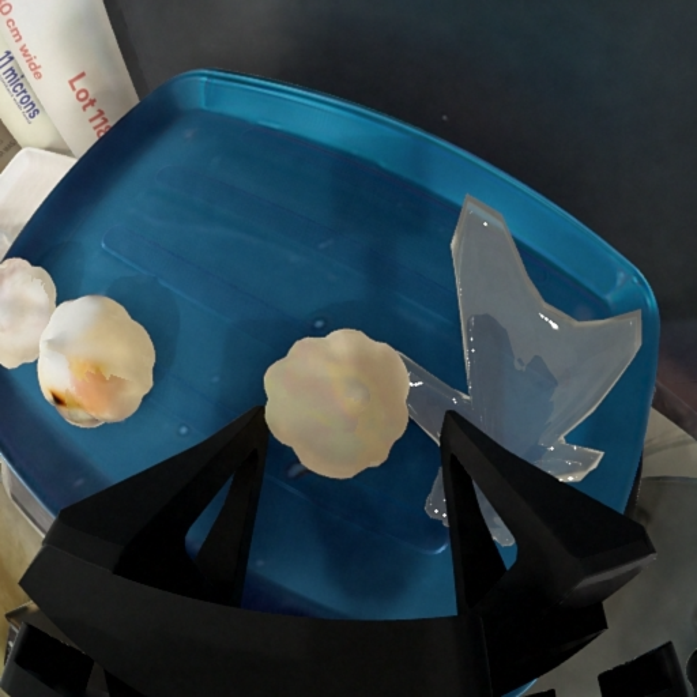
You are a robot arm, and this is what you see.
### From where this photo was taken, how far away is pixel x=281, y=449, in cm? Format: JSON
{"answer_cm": 11.8}

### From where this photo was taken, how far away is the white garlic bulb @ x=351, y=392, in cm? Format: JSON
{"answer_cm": 8.3}

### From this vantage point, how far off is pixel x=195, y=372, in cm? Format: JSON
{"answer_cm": 12.3}

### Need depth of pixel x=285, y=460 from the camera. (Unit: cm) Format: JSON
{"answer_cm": 11.7}

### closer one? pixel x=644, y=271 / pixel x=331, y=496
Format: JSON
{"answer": "pixel x=331, y=496"}

